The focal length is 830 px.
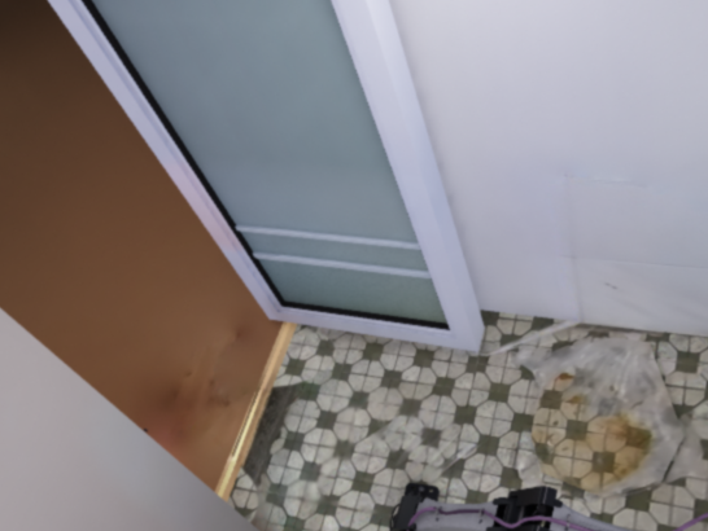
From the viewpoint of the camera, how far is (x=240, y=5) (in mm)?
1213

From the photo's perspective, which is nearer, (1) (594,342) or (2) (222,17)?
(2) (222,17)

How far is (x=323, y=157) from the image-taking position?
146.6cm

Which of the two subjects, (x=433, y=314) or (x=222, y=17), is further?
(x=433, y=314)

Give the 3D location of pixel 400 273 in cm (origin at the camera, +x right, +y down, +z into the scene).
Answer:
(9.5, 1.7, 171.7)

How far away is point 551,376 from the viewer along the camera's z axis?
1.81m

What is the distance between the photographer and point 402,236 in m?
1.61

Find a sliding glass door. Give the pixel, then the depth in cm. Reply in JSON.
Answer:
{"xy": [326, 166], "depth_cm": 148.7}

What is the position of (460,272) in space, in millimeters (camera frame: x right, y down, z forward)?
(214, 14, 1663)

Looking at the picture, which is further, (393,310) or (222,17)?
(393,310)

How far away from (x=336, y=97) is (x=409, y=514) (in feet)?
2.54

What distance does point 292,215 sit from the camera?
166.4 cm

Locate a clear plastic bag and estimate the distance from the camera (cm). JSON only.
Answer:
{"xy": [602, 434], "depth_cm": 170.2}

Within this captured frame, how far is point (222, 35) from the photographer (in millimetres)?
1279

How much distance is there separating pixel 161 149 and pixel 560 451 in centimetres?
100.0

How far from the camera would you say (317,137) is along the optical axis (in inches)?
56.08

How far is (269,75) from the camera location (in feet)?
4.35

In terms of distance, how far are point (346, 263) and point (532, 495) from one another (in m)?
0.64

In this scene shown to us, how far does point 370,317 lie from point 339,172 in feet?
1.70
